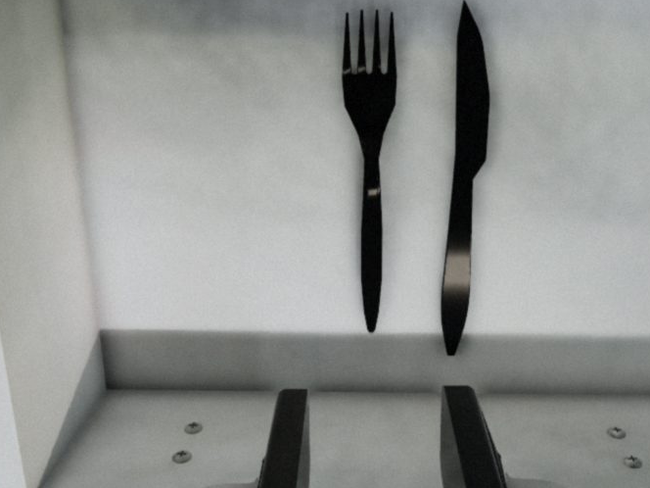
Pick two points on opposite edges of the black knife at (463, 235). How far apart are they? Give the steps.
Real span ≈ 15.3 cm
Endpoints: (456, 352), (476, 23)
Apparent span = √((476 - 456)² + (352 - 23)²) = 330 px
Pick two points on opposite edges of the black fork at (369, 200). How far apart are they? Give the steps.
Real span ≈ 12.2 cm
Endpoints: (369, 74), (369, 332)
Apparent span = 332 - 74 = 258 px
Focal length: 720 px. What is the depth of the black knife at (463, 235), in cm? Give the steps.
Depth = focal length · real span / apparent span = 720 · 15.3 / 330 = 33.4 cm
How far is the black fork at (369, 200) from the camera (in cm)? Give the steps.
Depth = focal length · real span / apparent span = 720 · 12.2 / 258 = 34.0 cm
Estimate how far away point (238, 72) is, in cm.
31.1
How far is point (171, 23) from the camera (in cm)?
30.5
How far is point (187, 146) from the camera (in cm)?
32.2
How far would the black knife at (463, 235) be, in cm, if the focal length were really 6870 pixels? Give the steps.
Depth = focal length · real span / apparent span = 6870 · 15.3 / 330 = 318.5 cm
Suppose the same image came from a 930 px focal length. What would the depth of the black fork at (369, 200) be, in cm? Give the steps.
Depth = focal length · real span / apparent span = 930 · 12.2 / 258 = 44.0 cm
